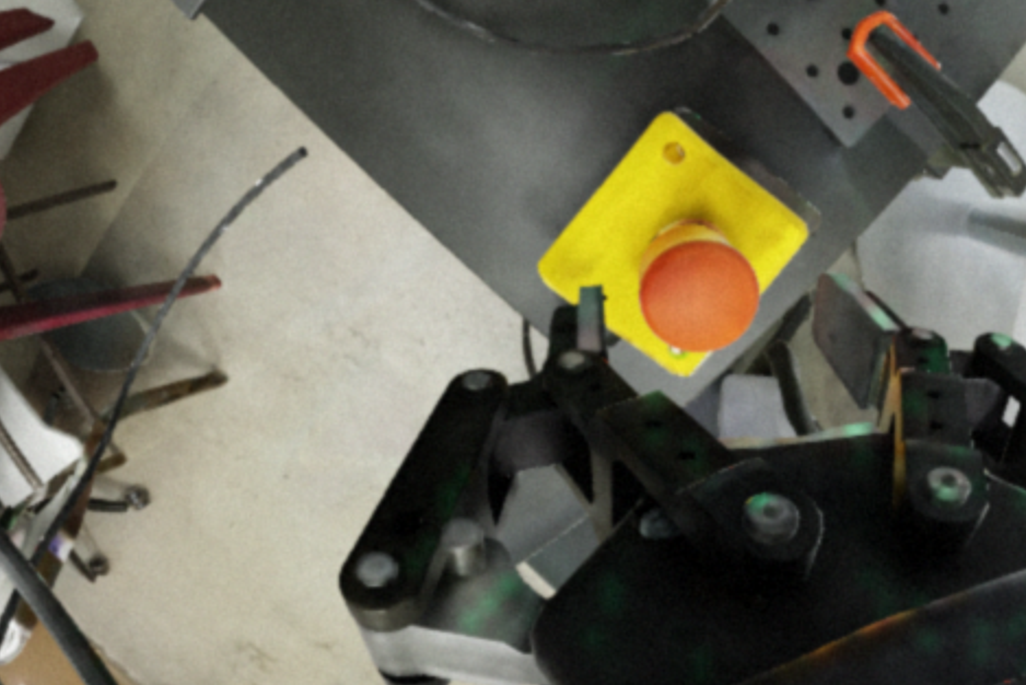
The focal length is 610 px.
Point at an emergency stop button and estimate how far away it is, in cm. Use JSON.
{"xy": [694, 298], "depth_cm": 17.8}
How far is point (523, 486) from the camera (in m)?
0.587
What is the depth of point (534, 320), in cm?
28.7
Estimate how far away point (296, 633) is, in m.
1.364
